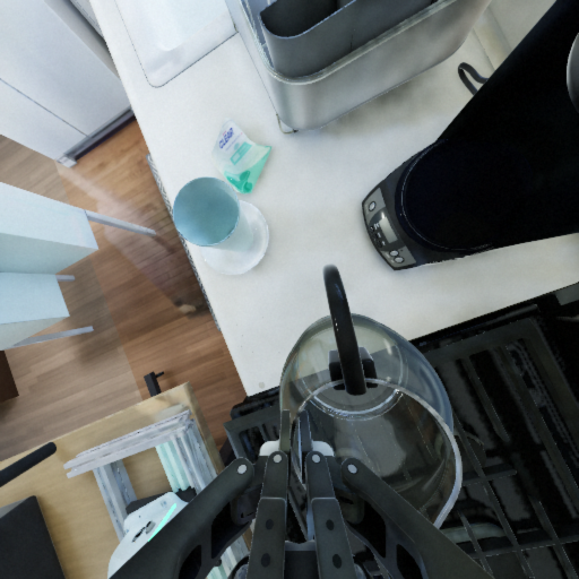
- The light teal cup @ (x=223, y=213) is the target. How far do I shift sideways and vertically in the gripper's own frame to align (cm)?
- left: 11.6 cm, up: 23.0 cm
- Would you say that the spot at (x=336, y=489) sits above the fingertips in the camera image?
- no
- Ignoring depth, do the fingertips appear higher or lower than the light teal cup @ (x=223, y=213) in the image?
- lower
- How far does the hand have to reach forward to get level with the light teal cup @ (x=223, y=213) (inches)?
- around 6.5 in
